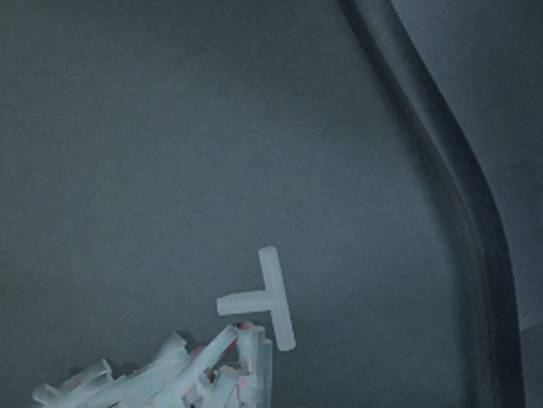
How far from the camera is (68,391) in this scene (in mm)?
105

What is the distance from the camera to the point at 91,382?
10.1 cm

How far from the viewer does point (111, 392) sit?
99 mm

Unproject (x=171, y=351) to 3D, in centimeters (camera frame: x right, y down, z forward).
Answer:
(-1.8, 2.6, 10.4)

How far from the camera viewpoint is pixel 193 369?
101mm

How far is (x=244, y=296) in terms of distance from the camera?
0.348 ft

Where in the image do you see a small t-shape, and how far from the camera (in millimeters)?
[278,303], 105 millimeters

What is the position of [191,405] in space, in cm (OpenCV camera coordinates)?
(-1.4, 3.6, 10.6)

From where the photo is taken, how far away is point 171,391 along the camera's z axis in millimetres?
99

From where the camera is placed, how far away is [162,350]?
0.10 m

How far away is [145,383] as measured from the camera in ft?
0.33
